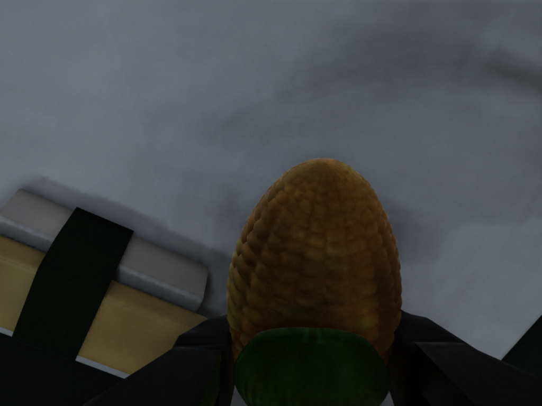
<question>Calculate the distance from the spot at pixel x=225, y=109 to the spot at pixel x=65, y=223. Measure in cm.</question>
<answer>Roughly 6.3 centimetres in a straight line.</answer>
<question>how far is the spot at pixel x=90, y=304 from the spot at pixel x=48, y=167 in real life
Measure in cm.</question>
<answer>approx 4.9 centimetres</answer>
<question>Is the spot at pixel x=65, y=223 more remote from the camera than the spot at pixel x=275, y=221?</question>
<answer>Yes.</answer>
<question>So is the spot at pixel x=48, y=167 further from the camera than 10 centimetres, would you say?</question>
<answer>Yes.</answer>
<question>Please estimate how far the spot at pixel x=531, y=8 lies from the spot at pixel x=105, y=98. Measure in cm.</question>
<answer>About 12.9 centimetres.</answer>
<question>Give me the range from the camera to the spot at pixel x=225, y=109. Measure in cm.</question>
<answer>17.7 centimetres.</answer>
<question>Give me the depth of the spot at pixel x=531, y=8. Measure in cm.</question>
<answer>I'd estimate 16.3 centimetres.</answer>
